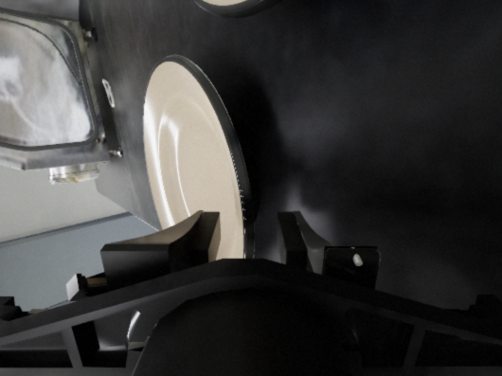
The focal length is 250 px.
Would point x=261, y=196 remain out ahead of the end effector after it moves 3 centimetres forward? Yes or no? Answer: Yes.
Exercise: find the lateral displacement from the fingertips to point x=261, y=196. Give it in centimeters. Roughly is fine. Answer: Right: 1 centimetre.
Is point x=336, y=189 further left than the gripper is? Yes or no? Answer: No.
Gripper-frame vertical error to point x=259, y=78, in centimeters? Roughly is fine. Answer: Up: 9 centimetres.
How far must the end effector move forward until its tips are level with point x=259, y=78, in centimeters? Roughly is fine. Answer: 7 centimetres.
